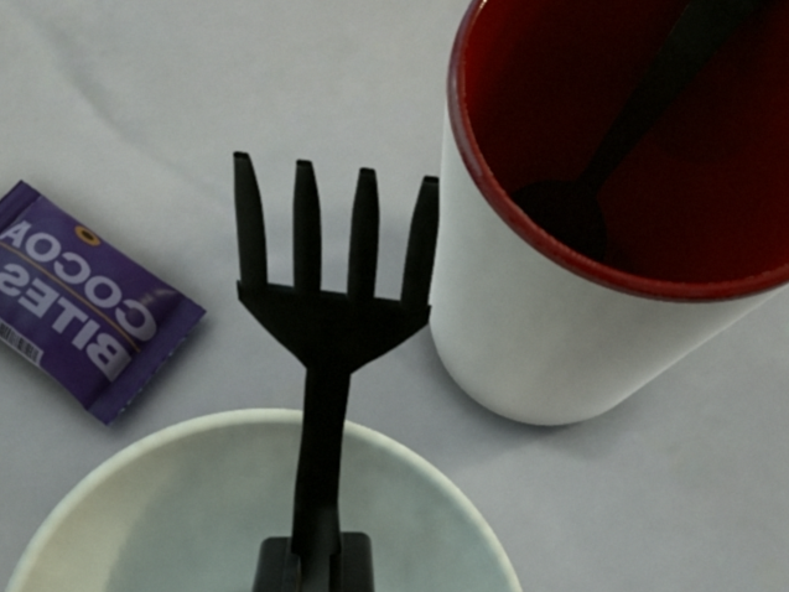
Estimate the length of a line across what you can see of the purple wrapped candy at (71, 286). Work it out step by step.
True size ≈ 4.0 cm
Endpoints: (21, 354), (106, 240)
Size in pixels = √((106 - 21)² + (354 - 240)²) = 142 px
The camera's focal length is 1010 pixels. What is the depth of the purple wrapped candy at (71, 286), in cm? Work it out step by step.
Distance from the camera = focal length × true size / size in pixels = 1010 × 4.0 / 142 = 28.5 cm
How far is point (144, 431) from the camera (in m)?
0.283
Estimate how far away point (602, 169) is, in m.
0.240
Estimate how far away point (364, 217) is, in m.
0.102
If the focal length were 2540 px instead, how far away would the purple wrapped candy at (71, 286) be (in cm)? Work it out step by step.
Distance from the camera = focal length × true size / size in pixels = 2540 × 4.0 / 142 = 71.5 cm
